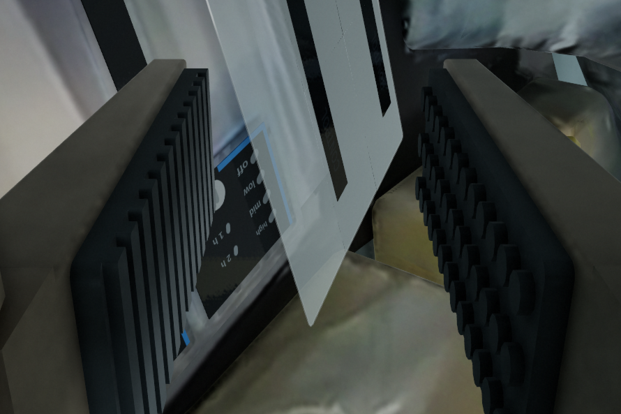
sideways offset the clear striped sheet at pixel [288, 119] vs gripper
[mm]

6 mm left

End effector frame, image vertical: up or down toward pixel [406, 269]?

down

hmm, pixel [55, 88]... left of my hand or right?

left

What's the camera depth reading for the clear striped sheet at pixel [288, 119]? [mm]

around 220 mm

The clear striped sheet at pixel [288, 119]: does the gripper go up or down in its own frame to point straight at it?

down

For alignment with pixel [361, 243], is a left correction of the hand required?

no

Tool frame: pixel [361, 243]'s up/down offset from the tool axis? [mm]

100 mm down

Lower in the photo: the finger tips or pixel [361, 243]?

pixel [361, 243]

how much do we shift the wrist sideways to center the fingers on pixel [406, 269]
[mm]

36 mm right

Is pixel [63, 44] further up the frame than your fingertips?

yes

